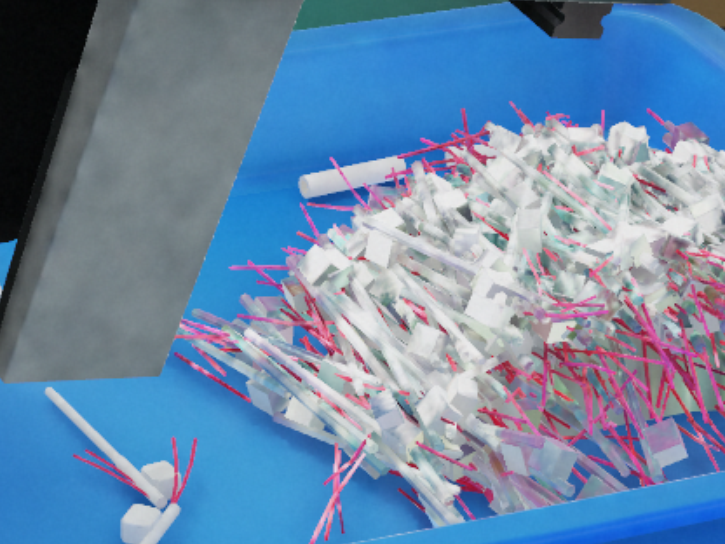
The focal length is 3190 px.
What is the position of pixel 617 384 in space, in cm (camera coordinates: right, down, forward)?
(6.2, 2.7, 78.0)

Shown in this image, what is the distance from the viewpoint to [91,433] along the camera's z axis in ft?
2.49

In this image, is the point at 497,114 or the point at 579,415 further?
the point at 497,114

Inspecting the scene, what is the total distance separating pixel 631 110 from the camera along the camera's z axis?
0.93 metres

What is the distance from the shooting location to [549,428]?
2.468 feet

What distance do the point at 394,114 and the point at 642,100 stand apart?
7.5 centimetres

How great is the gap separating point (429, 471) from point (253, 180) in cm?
17.8

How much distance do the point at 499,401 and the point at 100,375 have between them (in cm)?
34.4

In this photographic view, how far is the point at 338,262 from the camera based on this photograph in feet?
2.58

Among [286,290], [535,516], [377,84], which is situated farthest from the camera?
[377,84]

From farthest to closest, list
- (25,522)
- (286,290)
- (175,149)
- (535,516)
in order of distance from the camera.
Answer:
1. (286,290)
2. (25,522)
3. (535,516)
4. (175,149)

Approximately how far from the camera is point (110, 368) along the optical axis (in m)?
0.41

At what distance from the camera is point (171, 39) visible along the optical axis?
1.265 ft

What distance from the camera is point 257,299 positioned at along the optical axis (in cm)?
80.7

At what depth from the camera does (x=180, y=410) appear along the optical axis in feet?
2.56

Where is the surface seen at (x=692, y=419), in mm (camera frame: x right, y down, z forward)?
(79, 35, 764)

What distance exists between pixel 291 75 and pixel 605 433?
0.17 meters

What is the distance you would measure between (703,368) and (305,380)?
10.1cm

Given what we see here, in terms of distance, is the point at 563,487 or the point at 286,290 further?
the point at 286,290

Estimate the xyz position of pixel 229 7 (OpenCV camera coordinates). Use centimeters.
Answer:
(-1.6, -3.2, 38.7)

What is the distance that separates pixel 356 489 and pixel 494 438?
3.6cm

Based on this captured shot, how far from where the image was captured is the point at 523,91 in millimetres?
924
